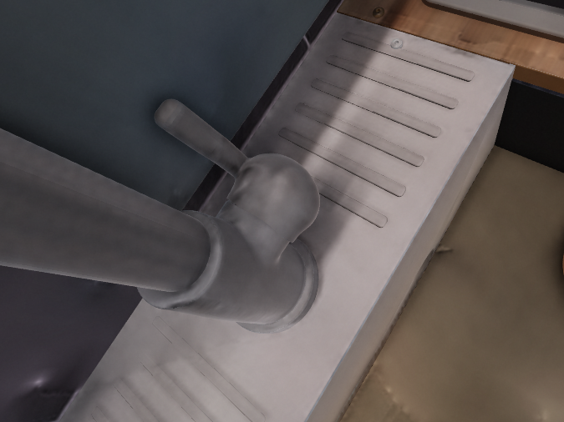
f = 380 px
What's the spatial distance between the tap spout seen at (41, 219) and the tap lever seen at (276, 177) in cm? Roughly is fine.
8 cm

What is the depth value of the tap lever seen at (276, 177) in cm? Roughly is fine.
14 cm

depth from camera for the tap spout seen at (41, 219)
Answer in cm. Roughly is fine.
8 cm

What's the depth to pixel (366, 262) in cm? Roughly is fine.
18 cm

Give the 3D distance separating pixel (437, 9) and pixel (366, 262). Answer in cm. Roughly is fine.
15 cm

